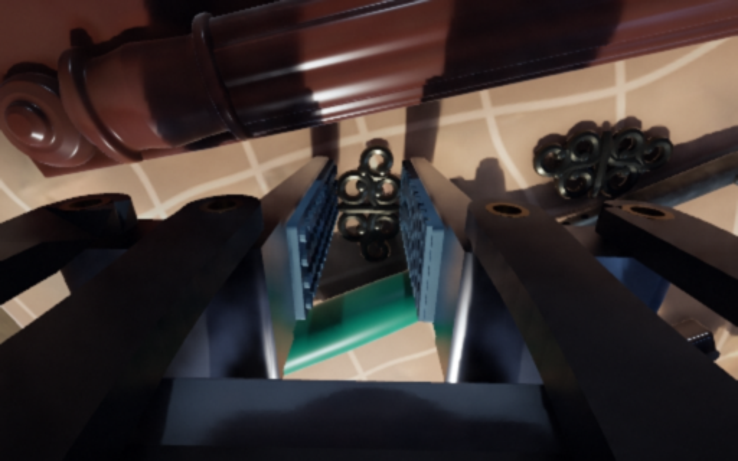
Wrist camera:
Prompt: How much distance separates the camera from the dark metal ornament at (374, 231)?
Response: 0.12 m.

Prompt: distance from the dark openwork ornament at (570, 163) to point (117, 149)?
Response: 0.13 m.

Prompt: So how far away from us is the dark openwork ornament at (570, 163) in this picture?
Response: 0.11 m.

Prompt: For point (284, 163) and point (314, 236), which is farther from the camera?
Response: Point (284, 163).

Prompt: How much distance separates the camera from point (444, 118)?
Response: 0.11 m.

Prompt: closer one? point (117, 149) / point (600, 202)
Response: Point (117, 149).

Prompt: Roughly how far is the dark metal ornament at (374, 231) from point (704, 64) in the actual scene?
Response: 0.12 m.

